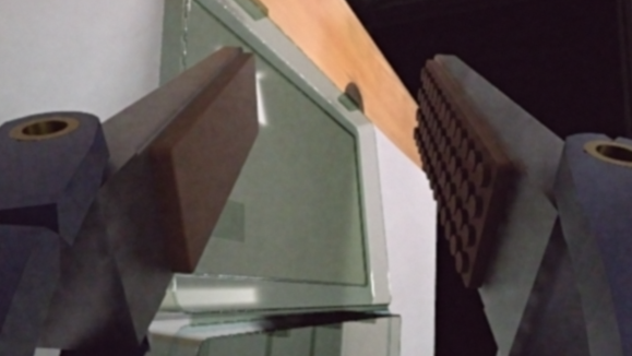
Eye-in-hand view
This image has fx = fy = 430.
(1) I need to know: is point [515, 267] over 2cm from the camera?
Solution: yes
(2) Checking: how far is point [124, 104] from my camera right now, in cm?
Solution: 14.9cm
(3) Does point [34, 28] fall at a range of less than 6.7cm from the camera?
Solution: no
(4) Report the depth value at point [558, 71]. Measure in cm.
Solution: 131.4cm
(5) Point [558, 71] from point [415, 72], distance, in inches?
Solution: 18.1in
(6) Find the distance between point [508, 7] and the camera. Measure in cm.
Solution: 143.2cm
